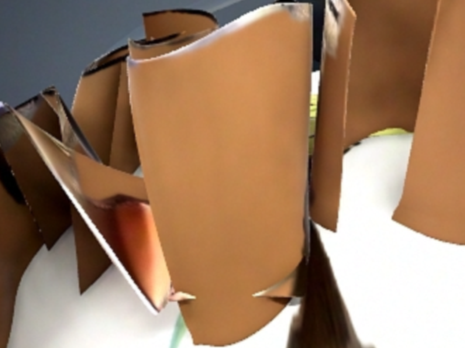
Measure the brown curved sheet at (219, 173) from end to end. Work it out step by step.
Real span ≈ 38.2 cm
Endpoints: (219, 28), (219, 346)
Span in the image = 346 - 28 = 318 px
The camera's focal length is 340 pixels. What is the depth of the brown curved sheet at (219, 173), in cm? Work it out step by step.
Depth = focal length × real span / span in the image = 340 × 38.2 / 318 = 40.8 cm
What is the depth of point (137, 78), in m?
0.388
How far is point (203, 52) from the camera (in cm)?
37.1
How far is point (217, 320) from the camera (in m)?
0.422
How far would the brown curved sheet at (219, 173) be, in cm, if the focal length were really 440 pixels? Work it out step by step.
Depth = focal length × real span / span in the image = 440 × 38.2 / 318 = 52.9 cm
